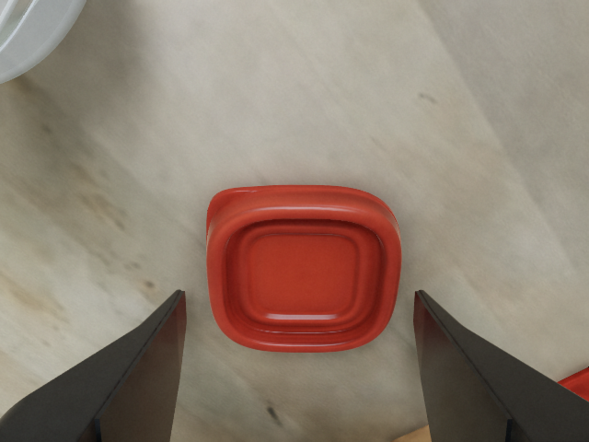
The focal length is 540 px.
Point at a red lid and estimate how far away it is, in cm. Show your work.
Pixel: (287, 260)
Endpoints: (206, 268), (401, 268)
Span in the image = 401 - 206 = 195 px
True span ≈ 6.5 cm
Depth = focal length × true span / span in the image = 540 × 6.5 / 195 = 18.0 cm
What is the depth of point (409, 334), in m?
0.213
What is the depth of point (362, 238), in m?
0.179
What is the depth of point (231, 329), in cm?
19.5
